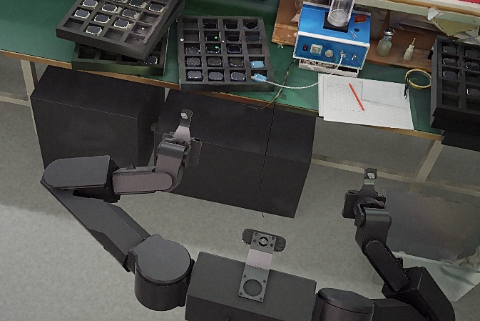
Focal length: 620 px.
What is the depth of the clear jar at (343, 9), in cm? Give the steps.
Physical span ~ 7.0 cm
Opposite edges: (331, 6), (351, 12)
Span in pixels = sqrt((351 - 331)**2 + (12 - 6)**2) = 21 px
Depth = focal length * physical span / span in pixels = 620 * 7.0 / 21 = 206.7 cm
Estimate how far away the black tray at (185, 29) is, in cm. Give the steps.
Physical span ~ 31.9 cm
Opposite edges: (177, 53), (269, 53)
Span in pixels = 269 - 177 = 92 px
Depth = focal length * physical span / span in pixels = 620 * 31.9 / 92 = 215.0 cm
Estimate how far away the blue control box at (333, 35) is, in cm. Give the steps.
Physical span ~ 24.3 cm
Opposite edges: (297, 29), (369, 42)
Span in pixels = sqrt((369 - 297)**2 + (42 - 29)**2) = 73 px
Depth = focal length * physical span / span in pixels = 620 * 24.3 / 73 = 206.4 cm
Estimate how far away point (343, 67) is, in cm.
217.8
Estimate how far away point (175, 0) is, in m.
2.22
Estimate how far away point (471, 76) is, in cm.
199.4
